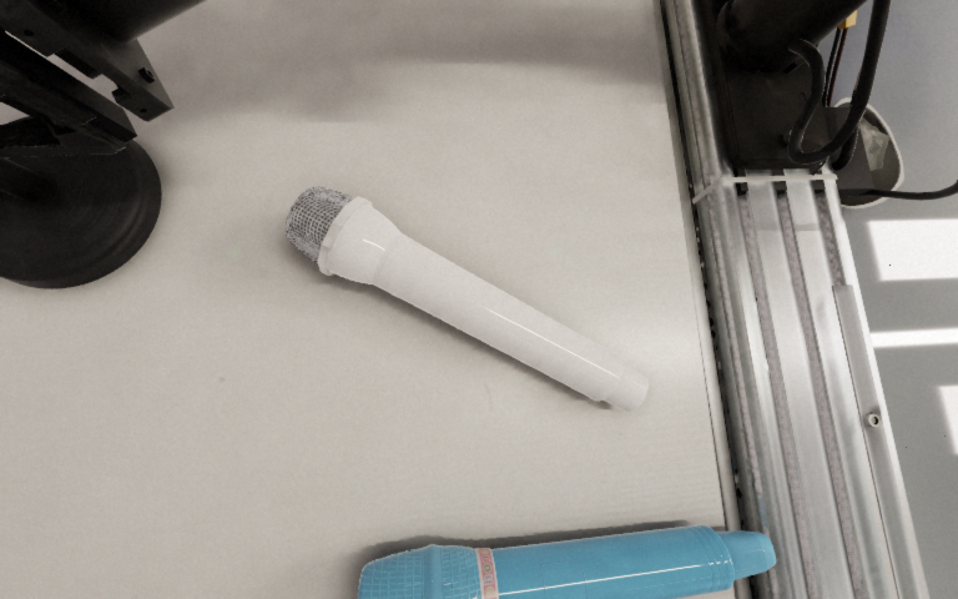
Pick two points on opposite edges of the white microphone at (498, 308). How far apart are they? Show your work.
Actual span ≈ 22.8 cm
Opposite edges: (290, 210), (646, 377)
Apparent span = √((646 − 290)² + (377 − 210)²) = 393 px
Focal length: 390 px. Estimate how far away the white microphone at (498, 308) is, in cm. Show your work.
Distance = focal length × actual span ÷ apparent span = 390 × 22.8 ÷ 393 = 22.6 cm
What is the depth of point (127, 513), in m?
0.22
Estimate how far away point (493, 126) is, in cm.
28.2
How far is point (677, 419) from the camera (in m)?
0.26
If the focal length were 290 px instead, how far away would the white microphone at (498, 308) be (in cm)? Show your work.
Distance = focal length × actual span ÷ apparent span = 290 × 22.8 ÷ 393 = 16.8 cm
